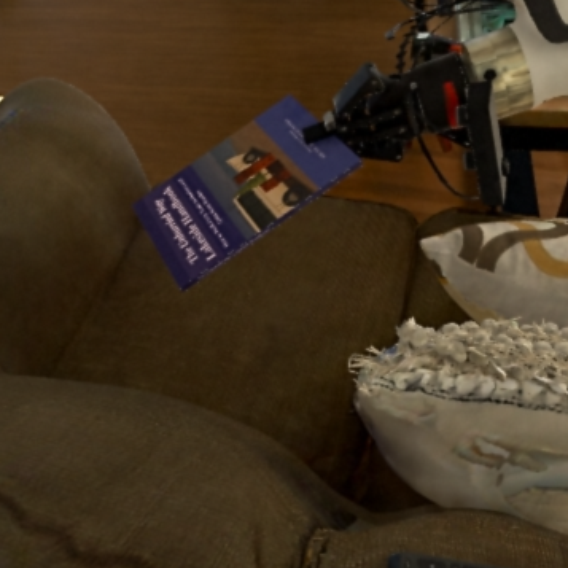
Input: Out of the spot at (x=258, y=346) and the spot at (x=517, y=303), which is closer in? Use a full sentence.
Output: Of the two, the spot at (x=258, y=346) and the spot at (x=517, y=303), the one nearest the camera is the spot at (x=517, y=303).
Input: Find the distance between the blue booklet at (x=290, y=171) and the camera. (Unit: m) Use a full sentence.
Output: The distance from the camera to the blue booklet at (x=290, y=171) comes out to 0.713 meters.
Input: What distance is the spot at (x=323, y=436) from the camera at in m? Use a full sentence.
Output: From the viewpoint of this photo, the spot at (x=323, y=436) is 1.029 meters away.
